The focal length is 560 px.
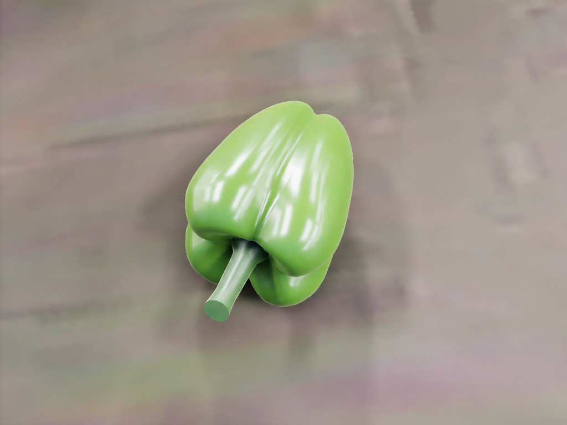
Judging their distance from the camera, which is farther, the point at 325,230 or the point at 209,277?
the point at 209,277

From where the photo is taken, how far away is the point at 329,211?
5.47 inches

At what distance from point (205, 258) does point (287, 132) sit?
4.1cm

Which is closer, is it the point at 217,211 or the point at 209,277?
the point at 217,211

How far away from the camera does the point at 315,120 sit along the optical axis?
161 millimetres

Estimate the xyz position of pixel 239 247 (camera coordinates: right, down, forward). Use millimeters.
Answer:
(-12, 9, 146)

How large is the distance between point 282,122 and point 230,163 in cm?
2.2

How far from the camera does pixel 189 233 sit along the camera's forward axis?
0.16m

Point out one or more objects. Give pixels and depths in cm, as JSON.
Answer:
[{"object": "green pepper", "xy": [293, 192], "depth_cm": 13.8}]

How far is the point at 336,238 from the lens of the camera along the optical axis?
5.53 inches

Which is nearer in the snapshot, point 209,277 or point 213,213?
point 213,213

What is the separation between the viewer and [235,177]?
13.5 cm

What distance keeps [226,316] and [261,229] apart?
23 millimetres

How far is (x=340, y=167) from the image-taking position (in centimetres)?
14.9

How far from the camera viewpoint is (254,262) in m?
0.15

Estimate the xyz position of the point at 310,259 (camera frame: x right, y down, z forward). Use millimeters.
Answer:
(7, 11, 136)

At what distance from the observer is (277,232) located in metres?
0.14

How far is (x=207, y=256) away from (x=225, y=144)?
0.03m
